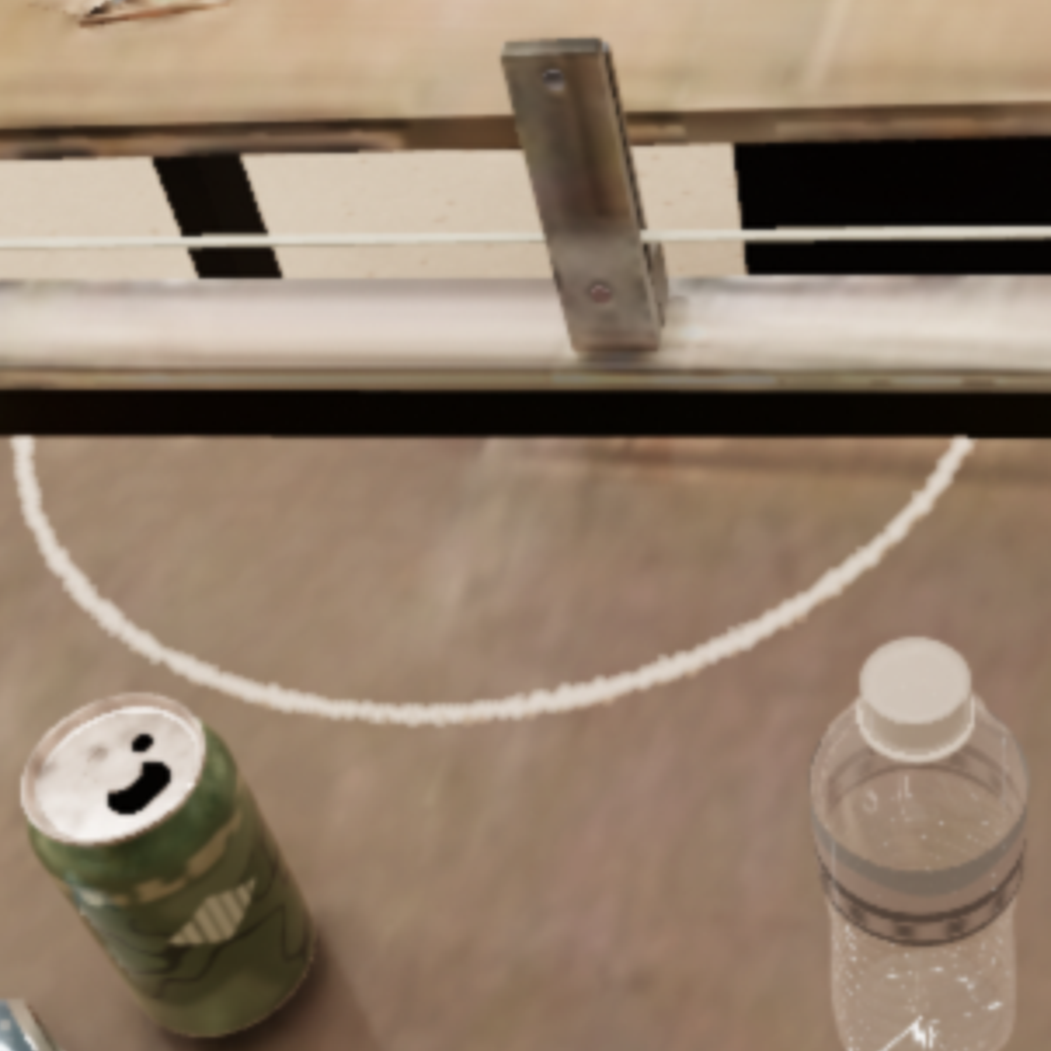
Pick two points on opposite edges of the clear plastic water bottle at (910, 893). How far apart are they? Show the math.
Physical span ~ 5.6 cm
Edge pixels: (825, 896), (1019, 890)
Apparent span = sqrt((1019 - 825)**2 + (896 - 890)**2) = 194 px
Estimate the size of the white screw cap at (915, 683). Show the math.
Physical span ~ 3.2 cm
Edge pixels: (915, 637), (915, 755)
Apparent span = 755 - 637 = 118 px
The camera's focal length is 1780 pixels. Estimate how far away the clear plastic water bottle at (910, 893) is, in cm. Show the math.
Distance = focal length * physical span / apparent span = 1780 * 5.6 / 194 = 51.4 cm
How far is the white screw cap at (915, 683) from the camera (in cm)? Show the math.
Distance = focal length * physical span / apparent span = 1780 * 3.2 / 118 = 48.3 cm
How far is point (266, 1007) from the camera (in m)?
0.615
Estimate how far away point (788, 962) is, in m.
0.627
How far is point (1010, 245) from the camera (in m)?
1.595
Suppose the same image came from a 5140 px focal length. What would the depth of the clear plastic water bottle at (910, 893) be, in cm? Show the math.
Distance = focal length * physical span / apparent span = 5140 * 5.6 / 194 = 148.4 cm
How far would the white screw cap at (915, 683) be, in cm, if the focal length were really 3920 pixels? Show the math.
Distance = focal length * physical span / apparent span = 3920 * 3.2 / 118 = 106.3 cm
